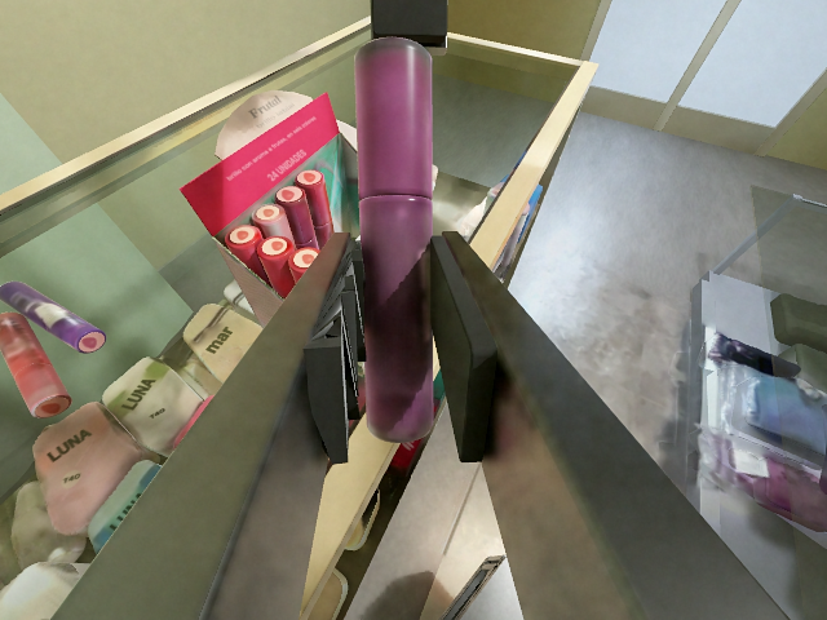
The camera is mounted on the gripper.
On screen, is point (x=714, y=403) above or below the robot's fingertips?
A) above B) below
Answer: B
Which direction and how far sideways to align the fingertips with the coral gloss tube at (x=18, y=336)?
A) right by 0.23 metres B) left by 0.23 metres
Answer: B
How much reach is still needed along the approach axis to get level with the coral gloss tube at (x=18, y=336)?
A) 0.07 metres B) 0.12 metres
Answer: B
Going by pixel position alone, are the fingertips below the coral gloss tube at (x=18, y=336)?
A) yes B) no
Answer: B
